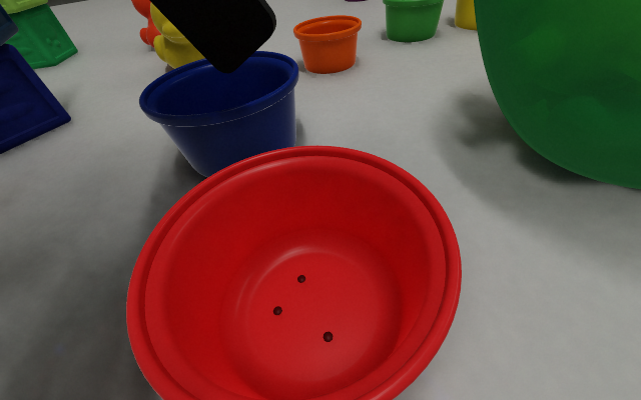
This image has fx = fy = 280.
1. Planning a pinch grasp on the small orange cup at (338, 46): how wide is it? Roughly is fine.
approx. 4cm
2. Do you think the small orange cup at (338, 46) or the red cup at (338, 243) is closer to the camera?
the red cup
